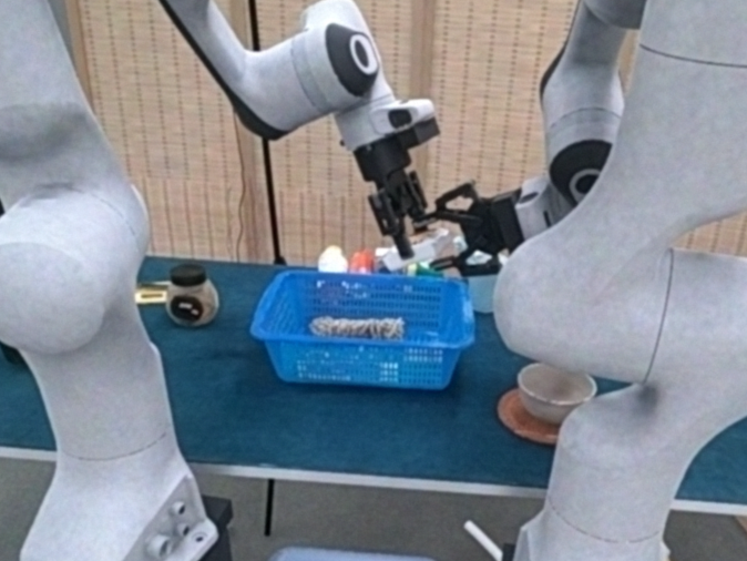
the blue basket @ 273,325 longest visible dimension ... 346 mm
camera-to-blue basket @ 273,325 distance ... 1082 mm
